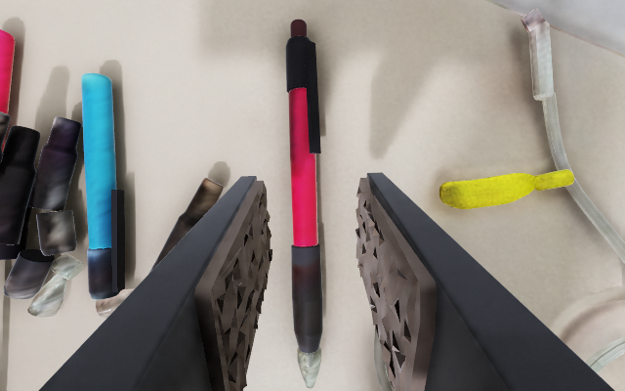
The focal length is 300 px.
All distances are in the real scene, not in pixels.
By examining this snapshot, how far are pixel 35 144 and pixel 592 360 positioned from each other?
21.7cm

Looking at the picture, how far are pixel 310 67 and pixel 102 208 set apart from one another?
9.4cm

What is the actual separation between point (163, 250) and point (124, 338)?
0.09 meters

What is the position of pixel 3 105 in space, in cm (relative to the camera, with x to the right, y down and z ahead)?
(-12.1, -3.5, 11.8)

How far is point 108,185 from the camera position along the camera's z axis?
115 mm

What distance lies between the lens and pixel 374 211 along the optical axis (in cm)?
6.0

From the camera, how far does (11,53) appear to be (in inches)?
4.69

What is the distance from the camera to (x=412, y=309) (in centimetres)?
3.8

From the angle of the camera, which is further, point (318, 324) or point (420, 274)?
point (318, 324)

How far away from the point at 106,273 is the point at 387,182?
0.11 m

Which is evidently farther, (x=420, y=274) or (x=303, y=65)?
(x=303, y=65)

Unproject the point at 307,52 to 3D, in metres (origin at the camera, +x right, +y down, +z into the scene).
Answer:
(-0.002, -0.053, 0.110)

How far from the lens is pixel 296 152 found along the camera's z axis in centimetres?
11.2

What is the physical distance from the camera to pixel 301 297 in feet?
0.36

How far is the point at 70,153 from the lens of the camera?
0.12 m

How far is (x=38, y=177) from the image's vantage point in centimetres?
11.2
